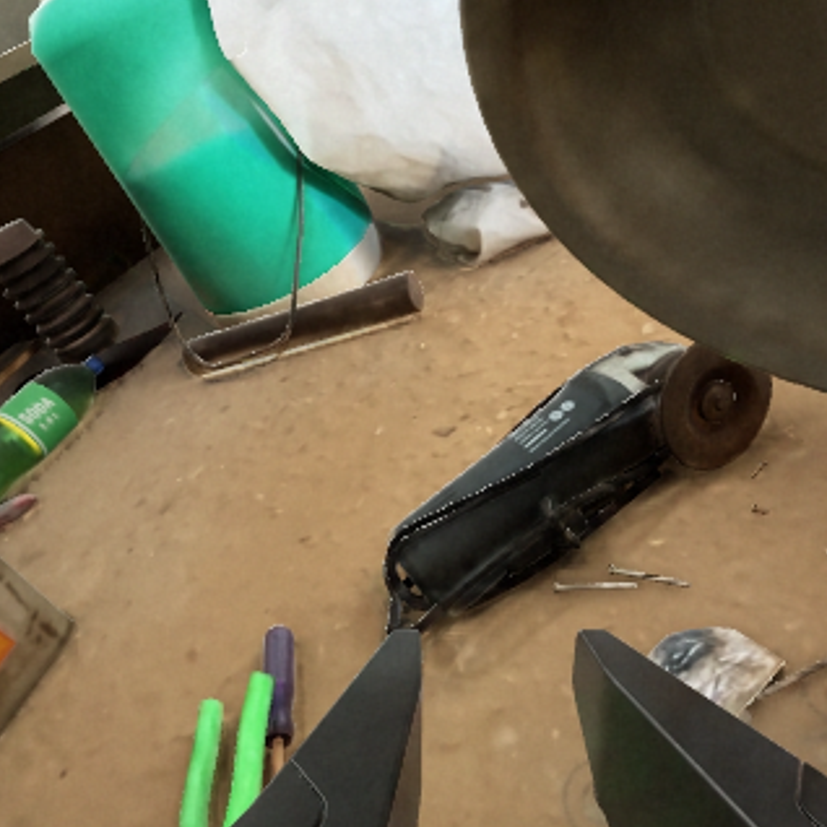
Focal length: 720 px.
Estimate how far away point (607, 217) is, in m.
0.12
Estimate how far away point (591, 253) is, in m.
0.12
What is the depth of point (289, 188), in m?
0.91
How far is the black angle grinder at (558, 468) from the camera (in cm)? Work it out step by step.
Real span ≈ 9.5 cm
Edge pixels: (528, 416), (594, 530)
Span in pixels = sqrt((594 - 528)^2 + (530 - 416)^2) = 132 px
Depth = focal length * real span / span in pixels = 720 * 9.5 / 132 = 51.8 cm
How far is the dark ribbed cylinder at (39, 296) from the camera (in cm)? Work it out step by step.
Real span ≈ 10.5 cm
Edge pixels: (22, 311), (72, 270)
Span in pixels = sqrt((72 - 22)^2 + (311 - 270)^2) = 65 px
Depth = focal length * real span / span in pixels = 720 * 10.5 / 65 = 116.3 cm
